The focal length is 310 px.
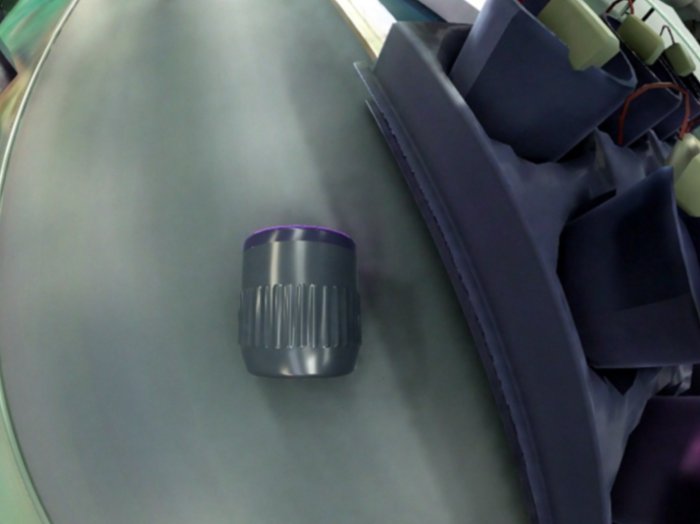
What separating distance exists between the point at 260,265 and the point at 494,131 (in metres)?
0.106

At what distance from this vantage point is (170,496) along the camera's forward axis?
136 mm

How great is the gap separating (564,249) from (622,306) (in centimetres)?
3.2

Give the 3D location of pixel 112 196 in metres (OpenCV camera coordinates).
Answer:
(-0.178, -0.049, 0.183)

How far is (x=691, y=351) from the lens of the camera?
1.67 inches

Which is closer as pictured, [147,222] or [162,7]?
[147,222]

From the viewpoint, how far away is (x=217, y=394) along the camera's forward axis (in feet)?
0.524

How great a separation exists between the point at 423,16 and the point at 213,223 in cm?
31.9

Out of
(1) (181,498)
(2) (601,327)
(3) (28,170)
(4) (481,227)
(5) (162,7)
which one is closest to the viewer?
(2) (601,327)

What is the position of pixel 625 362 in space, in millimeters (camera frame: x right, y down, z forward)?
(88, 32, 68)

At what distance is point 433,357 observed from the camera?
17.8 centimetres

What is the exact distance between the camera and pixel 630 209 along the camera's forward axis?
2.41 inches

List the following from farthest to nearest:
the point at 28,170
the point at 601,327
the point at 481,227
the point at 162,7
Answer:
the point at 162,7 > the point at 28,170 > the point at 481,227 > the point at 601,327

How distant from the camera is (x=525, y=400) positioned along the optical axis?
96 mm

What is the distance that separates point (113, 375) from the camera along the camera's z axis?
0.152 meters

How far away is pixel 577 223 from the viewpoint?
0.090 meters

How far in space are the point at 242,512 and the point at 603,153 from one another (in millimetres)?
271

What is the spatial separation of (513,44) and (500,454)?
22.3 centimetres

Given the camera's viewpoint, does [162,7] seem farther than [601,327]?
Yes

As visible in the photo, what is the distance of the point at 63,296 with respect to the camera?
16.0 cm

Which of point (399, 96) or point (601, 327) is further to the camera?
point (399, 96)

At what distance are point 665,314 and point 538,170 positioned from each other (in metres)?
0.061

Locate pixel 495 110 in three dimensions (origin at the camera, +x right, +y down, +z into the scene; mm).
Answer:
(49, -52, 90)
